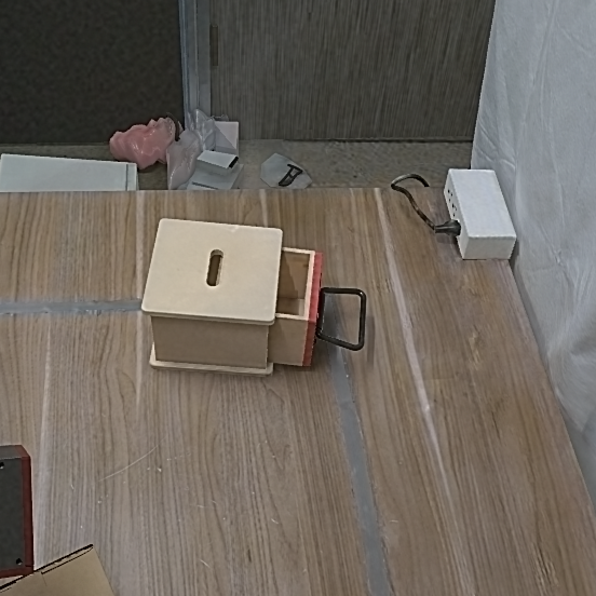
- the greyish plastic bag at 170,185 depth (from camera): 2.527 meters
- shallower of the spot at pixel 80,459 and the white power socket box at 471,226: the spot at pixel 80,459
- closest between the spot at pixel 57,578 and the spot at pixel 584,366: the spot at pixel 57,578
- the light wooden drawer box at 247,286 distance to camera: 1.058 meters
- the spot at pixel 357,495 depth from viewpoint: 1.007 meters
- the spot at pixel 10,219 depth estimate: 1.264 meters
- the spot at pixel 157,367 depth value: 1.106 meters
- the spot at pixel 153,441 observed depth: 1.041 meters
